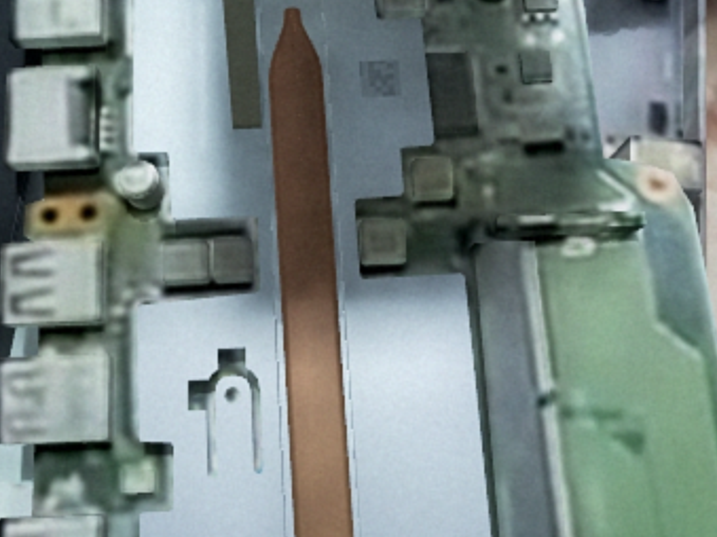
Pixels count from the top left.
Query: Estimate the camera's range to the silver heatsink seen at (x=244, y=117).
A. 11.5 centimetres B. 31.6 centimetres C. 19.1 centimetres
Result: A
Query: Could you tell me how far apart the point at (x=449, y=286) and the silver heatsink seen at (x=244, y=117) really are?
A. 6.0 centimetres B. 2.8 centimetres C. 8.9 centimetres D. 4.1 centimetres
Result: D
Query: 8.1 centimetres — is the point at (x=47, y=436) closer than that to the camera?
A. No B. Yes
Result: A
